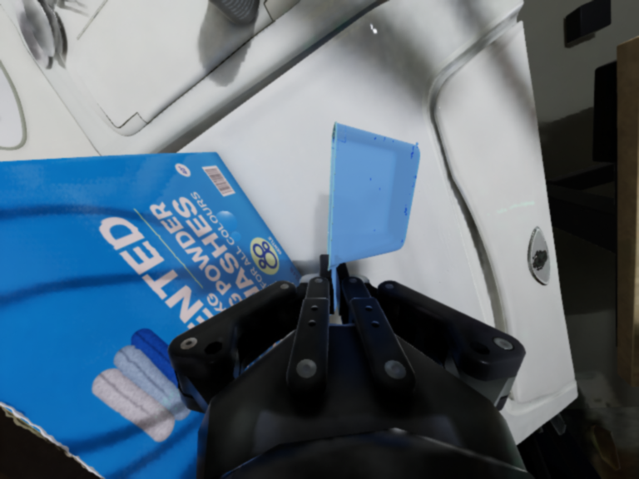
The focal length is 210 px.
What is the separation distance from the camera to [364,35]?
0.663ft

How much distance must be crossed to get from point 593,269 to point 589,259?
0.205 ft

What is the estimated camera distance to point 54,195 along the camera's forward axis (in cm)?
12.7

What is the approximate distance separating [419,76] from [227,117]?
8.60 inches

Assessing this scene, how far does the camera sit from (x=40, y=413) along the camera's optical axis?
0.092m

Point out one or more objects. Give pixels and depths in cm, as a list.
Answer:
- spoon (46, 34): 25.1 cm
- large white panel (492, 121): 24.1 cm
- blue scoop (384, 165): 10.5 cm

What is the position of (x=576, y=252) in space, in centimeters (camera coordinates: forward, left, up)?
(102.0, -122.7, -6.2)

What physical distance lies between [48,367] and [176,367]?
0.082m

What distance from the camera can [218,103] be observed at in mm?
258

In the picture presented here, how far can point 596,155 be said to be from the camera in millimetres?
335

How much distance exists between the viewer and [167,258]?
0.543ft

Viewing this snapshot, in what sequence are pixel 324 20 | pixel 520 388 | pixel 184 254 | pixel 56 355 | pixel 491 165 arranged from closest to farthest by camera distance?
pixel 56 355, pixel 184 254, pixel 324 20, pixel 491 165, pixel 520 388

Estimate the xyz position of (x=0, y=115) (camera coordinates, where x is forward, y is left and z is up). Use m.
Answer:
(0.261, 0.390, 0.152)

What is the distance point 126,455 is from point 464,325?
0.568 ft

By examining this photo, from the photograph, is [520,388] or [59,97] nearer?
[59,97]

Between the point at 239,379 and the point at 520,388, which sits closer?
the point at 239,379

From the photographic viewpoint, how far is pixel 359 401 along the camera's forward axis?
6.0cm

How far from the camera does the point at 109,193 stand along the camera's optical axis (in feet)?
0.499
